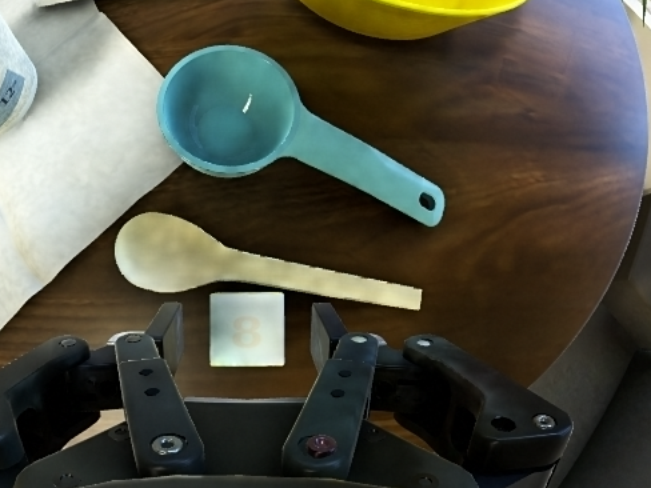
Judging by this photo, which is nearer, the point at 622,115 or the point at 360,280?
the point at 360,280

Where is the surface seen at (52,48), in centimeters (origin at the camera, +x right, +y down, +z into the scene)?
(-15.9, -11.8, 18.5)

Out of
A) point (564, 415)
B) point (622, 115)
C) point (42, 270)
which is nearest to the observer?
point (564, 415)

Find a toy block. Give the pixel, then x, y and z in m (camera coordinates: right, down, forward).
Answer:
(240,327), at (-0.033, 0.033, 0.155)

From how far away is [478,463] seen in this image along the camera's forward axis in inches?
2.82

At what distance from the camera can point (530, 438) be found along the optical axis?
0.226 feet

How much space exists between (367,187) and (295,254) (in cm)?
4.6

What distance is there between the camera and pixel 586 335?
3.051 feet

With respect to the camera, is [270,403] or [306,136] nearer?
[270,403]

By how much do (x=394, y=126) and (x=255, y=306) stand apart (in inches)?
4.72

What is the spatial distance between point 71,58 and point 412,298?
0.747 feet

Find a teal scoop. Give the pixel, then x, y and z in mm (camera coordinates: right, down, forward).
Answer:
(200, 108), at (-60, -67, 187)

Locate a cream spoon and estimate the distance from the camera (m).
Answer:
[140, 251], 0.175 m

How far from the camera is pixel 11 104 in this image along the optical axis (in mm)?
159

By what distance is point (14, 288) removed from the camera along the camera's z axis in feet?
0.533

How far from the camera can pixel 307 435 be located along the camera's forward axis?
66mm

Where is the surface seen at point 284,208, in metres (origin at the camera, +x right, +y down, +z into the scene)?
(-0.019, -0.017, 0.194)

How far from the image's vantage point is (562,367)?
0.910 metres

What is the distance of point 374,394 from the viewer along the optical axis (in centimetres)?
11.5

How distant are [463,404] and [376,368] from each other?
2.9cm
